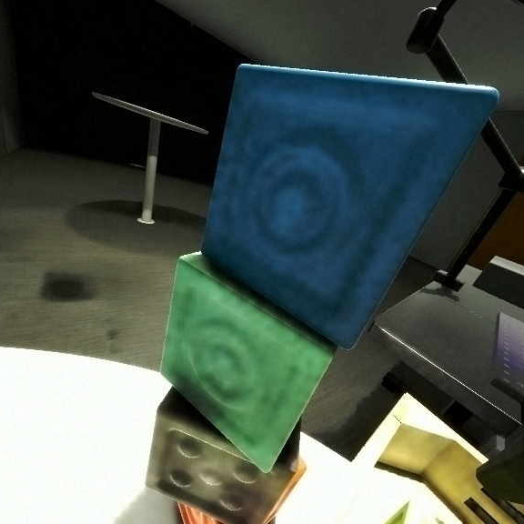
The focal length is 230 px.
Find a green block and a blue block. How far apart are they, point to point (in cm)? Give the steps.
Green block: at (216, 326), depth ≈ 7.1 cm
Blue block: at (289, 155), depth ≈ 5.4 cm
Gap across the image ≈ 4.8 cm
Depth gap = 7.1 - 5.4 = 1.7 cm
Distance = sqrt(gap across the image^2 + depth gap^2) = sqrt(4.8^2 + 1.7^2) = 5.1 cm
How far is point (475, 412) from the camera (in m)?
0.283
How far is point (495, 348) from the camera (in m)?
0.388
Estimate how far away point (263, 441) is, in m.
0.071
